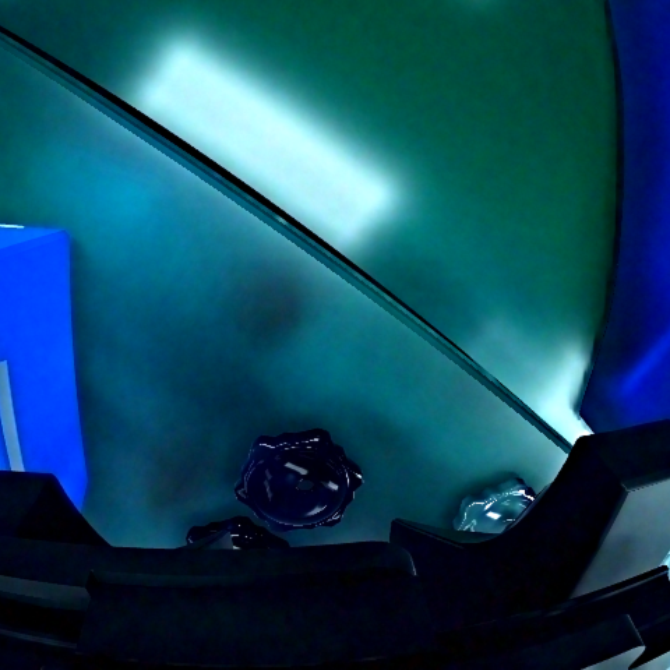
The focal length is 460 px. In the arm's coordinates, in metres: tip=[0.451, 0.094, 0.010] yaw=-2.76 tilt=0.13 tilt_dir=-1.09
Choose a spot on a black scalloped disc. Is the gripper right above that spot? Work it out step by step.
Black scalloped disc: at (295, 510)
Going straight down, the gripper lands at: (309, 509)
Offset right in the picture ~ -0.006 m
Offset up in the picture ~ -0.001 m
Picture right, in the arm's axes = (cos(yaw), sin(yaw)) = (cos(-2.76), sin(-2.76)) = (-0.928, -0.372)
Picture up, in the arm's axes = (-sin(yaw), cos(yaw)) = (0.372, -0.928)
Move = offset right * picture right + offset up * picture up = -0.006 * (-0.928, -0.372) + (-0.001) * (0.372, -0.928) = (0.005, 0.003) m
Goal = tip + move = (0.451, 0.094) + (0.005, 0.003) = (0.456, 0.097) m
Distance to move = sqrt(0.005**2 + 0.003**2) = 0.006 m
Lined up (within 0.02 m)? 0.006 < 0.02, so yes
